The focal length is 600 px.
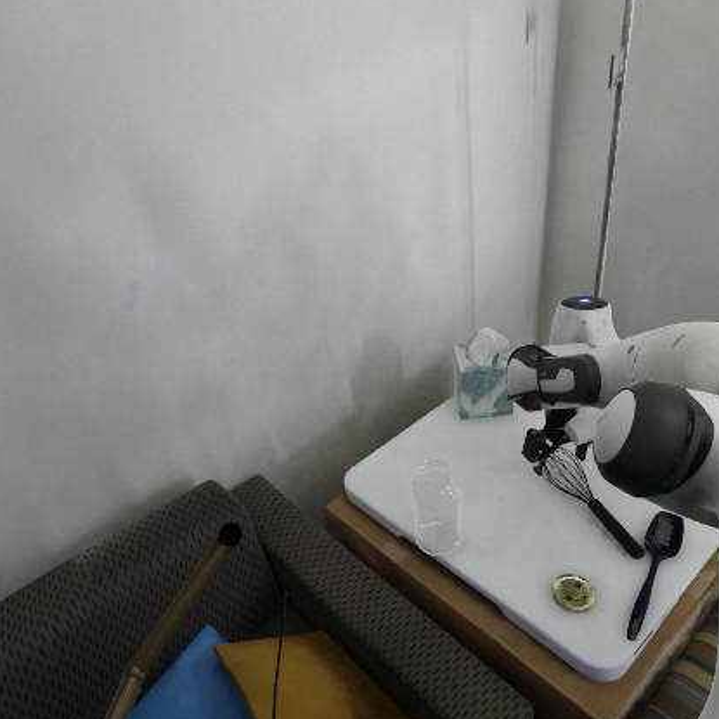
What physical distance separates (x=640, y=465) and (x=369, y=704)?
0.728m

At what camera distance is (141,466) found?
44.70 inches

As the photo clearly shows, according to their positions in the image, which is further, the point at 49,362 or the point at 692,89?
the point at 692,89

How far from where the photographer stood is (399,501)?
115.2 centimetres

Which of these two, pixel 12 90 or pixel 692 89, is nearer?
pixel 12 90

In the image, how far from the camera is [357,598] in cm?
104.1

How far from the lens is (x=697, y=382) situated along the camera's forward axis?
0.557 metres

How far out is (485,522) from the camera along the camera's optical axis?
3.564 ft

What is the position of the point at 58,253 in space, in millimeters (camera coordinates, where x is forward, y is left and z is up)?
(911, 458, 158)

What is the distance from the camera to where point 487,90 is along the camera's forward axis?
142.9cm

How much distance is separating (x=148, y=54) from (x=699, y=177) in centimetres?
120.4

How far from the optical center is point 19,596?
0.970 metres

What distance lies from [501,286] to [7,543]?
1.361 meters

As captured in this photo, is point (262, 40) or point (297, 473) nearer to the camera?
point (262, 40)

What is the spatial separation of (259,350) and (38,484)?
18.61 inches

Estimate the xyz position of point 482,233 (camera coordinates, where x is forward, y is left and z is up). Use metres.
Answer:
(1.602, -0.318, 0.325)

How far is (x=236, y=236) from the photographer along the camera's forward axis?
1.110 metres
